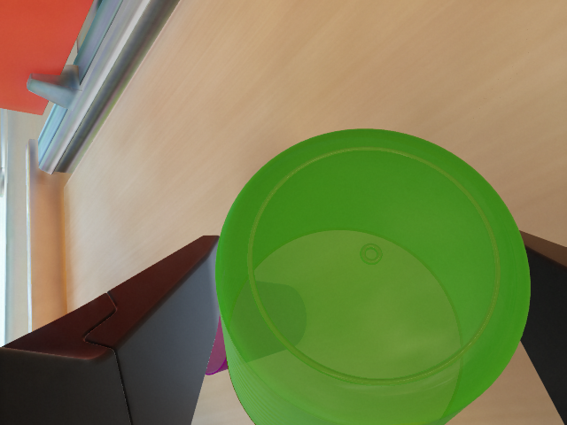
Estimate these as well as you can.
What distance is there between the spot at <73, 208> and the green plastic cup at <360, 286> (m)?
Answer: 1.003 metres
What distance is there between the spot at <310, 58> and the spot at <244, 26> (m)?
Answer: 0.125 metres
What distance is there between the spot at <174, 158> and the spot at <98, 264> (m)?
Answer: 0.318 metres
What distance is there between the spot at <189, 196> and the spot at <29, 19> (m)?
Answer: 0.376 metres
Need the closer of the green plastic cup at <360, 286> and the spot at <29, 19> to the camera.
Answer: The green plastic cup at <360, 286>
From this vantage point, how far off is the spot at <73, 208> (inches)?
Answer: 38.7 inches
